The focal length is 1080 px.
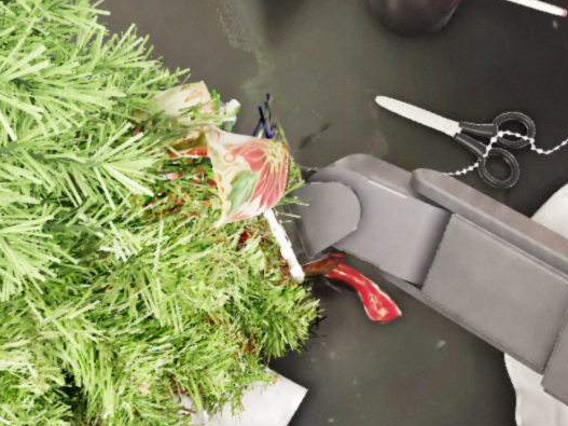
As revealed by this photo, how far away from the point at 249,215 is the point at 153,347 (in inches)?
3.44

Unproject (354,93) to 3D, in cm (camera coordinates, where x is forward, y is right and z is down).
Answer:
(91.5, 5.9, -10.2)

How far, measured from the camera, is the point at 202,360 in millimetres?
618

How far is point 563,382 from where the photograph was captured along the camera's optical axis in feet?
2.190

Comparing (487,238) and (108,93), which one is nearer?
(108,93)

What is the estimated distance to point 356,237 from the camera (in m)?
0.755

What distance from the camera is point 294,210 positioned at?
75.9 cm

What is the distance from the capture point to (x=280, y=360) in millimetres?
863

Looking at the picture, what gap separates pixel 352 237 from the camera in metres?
0.756

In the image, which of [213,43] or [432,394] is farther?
[213,43]

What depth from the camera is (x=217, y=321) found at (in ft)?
2.343

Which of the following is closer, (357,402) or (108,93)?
(108,93)

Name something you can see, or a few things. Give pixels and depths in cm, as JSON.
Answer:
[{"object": "black handled scissors", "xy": [451, 131], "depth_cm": 90.3}]

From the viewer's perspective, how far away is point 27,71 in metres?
0.345

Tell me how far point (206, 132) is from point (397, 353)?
382 mm

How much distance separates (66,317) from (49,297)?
21 millimetres

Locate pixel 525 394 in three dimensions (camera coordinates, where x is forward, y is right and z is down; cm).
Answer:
(84.1, 18.8, 14.1)

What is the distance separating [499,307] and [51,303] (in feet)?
1.058
